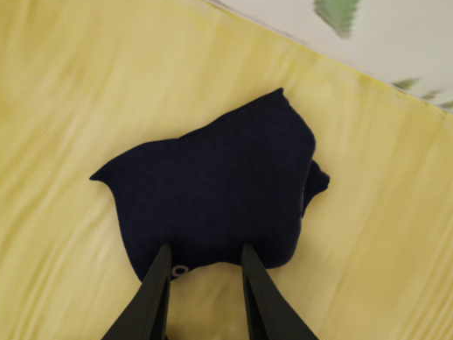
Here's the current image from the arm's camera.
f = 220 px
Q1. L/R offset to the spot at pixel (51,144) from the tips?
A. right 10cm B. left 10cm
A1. B

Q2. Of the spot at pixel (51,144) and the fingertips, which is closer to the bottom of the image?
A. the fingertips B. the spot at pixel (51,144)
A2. A

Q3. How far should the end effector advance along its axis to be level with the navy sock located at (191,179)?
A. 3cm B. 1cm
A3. A

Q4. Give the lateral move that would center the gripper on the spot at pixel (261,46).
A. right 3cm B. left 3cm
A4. A

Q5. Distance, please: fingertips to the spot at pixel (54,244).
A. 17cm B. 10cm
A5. B

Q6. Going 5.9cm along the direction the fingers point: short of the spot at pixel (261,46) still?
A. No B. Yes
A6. B

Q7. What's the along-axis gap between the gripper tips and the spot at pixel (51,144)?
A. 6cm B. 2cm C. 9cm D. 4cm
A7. A

